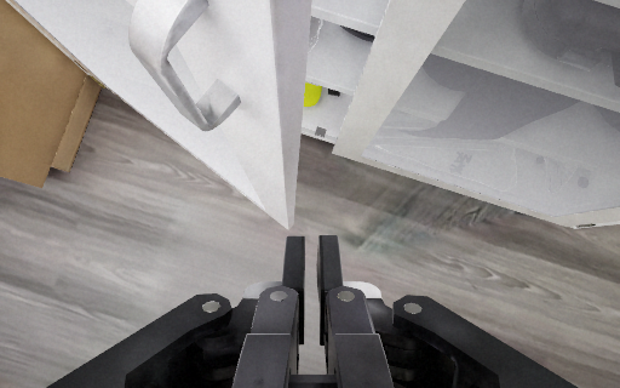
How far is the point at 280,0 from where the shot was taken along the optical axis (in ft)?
0.424

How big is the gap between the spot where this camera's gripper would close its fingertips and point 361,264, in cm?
113.5

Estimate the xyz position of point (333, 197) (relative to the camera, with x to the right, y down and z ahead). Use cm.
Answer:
(6.1, 0.8, 133.2)

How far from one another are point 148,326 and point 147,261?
1221mm

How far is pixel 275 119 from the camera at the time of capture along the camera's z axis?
237mm

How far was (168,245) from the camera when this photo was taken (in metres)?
1.302

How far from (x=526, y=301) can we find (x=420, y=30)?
0.996 metres

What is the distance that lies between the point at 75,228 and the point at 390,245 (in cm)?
79.6

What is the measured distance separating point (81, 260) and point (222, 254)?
349 millimetres

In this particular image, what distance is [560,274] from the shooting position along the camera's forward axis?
1329mm

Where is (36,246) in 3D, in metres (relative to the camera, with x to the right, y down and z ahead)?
(-0.681, 0.131, 1.290)

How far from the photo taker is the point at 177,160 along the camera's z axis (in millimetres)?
1329

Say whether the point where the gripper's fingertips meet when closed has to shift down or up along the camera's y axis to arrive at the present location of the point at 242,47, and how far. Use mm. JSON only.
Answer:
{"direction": "up", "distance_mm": 74}

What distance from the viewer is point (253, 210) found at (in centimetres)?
132.0

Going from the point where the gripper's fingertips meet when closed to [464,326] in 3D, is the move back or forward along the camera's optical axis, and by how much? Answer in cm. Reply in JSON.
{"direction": "back", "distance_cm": 5.9}

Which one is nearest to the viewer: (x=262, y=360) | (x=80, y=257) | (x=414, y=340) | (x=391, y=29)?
(x=262, y=360)

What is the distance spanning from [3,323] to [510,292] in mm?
1265

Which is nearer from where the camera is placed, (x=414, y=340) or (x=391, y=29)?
(x=414, y=340)

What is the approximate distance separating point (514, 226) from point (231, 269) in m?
0.734

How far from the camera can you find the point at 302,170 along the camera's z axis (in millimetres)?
1338

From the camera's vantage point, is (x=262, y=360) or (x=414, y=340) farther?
(x=414, y=340)

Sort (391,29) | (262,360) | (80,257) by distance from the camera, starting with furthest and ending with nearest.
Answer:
1. (80,257)
2. (391,29)
3. (262,360)

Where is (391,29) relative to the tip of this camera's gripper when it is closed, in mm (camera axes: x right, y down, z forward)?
(87, -201, 358)

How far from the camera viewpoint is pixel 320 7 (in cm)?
65.4

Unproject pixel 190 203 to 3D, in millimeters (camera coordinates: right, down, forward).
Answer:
(-304, 23, 1317)

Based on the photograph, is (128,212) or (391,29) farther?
(128,212)

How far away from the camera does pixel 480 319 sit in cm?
130.8
